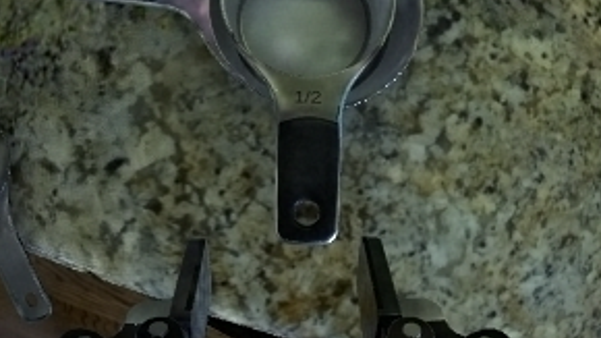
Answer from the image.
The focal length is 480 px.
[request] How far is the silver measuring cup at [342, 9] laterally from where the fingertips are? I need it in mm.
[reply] 28 to the right
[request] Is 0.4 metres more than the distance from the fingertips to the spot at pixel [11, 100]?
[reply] yes
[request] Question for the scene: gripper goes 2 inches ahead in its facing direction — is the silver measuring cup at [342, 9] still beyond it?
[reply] yes
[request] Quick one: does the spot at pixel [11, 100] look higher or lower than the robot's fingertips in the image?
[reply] higher
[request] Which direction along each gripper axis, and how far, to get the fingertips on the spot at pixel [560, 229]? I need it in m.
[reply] 0.156 to the right; 0.039 down; 0.069 forward
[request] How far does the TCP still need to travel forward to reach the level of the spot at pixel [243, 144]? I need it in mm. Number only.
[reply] 88
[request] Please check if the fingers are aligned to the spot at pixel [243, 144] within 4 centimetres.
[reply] yes
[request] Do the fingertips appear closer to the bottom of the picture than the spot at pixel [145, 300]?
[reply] no
